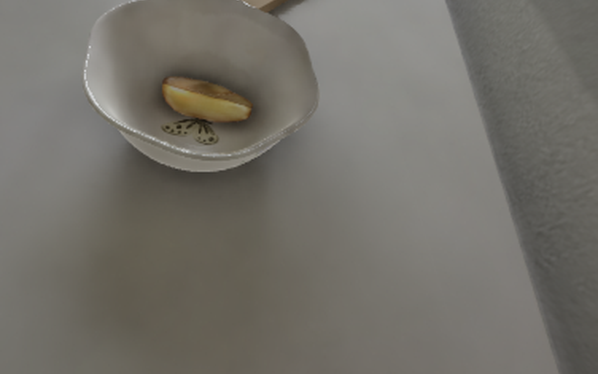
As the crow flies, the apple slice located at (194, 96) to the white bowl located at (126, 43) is forty-seven millimetres.
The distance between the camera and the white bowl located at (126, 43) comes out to one hundred seventy-one millimetres.
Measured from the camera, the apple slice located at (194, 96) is one hundred eighty-eight millimetres away.
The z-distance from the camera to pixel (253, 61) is two hundred eleven millimetres.
